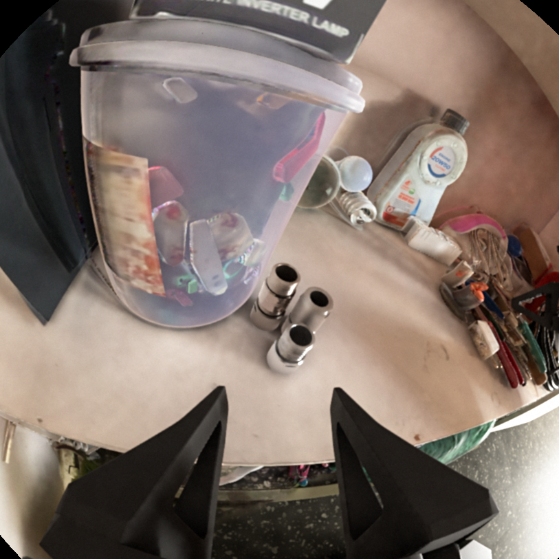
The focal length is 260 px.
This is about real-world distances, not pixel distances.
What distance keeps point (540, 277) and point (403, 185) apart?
50.9cm

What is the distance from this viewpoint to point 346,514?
0.062 meters

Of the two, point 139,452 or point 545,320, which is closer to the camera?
point 139,452

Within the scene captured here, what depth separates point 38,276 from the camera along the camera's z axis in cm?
13.8

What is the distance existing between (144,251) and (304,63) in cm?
11.3

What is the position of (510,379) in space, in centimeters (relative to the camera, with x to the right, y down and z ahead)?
(36.0, 14.9, 26.6)

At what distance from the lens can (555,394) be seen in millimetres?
386

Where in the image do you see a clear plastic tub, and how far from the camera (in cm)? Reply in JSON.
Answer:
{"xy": [224, 152], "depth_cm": 9.0}

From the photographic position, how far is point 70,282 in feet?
0.572

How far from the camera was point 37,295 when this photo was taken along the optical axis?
5.36 inches

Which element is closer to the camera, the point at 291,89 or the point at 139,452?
the point at 139,452

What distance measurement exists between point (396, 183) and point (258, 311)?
331 mm

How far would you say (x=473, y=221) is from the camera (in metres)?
0.432

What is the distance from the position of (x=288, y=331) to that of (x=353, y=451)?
98 mm

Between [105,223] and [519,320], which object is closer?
[105,223]

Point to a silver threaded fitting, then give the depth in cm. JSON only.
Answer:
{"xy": [283, 291], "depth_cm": 18.0}

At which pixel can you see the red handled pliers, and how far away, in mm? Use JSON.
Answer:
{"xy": [511, 370], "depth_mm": 270}

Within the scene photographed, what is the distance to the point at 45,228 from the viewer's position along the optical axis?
0.142 meters

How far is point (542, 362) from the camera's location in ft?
0.894

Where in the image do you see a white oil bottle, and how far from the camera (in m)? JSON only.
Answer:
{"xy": [416, 177], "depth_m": 0.369}

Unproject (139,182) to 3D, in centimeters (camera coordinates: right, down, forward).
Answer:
(-5.9, -4.2, 9.4)
